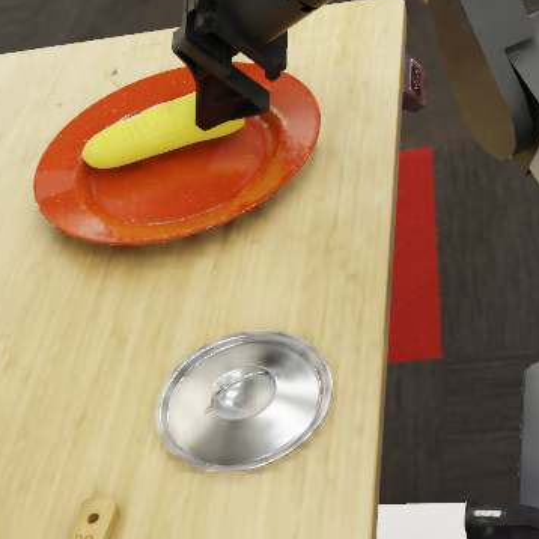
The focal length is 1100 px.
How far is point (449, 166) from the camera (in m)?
2.20
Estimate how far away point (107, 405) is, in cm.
76.1
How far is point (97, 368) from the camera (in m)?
0.79
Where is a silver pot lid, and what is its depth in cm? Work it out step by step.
Position in the image: (247, 389)
Endpoints: (156, 429), (331, 371)
Apparent size = sqrt((331 - 156)**2 + (429 - 371)**2) = 184 px
Physical size ~ 12.1 cm
Distance from the camera = focal length * physical size / apparent size = 1100 * 12.1 / 184 = 72.3 cm
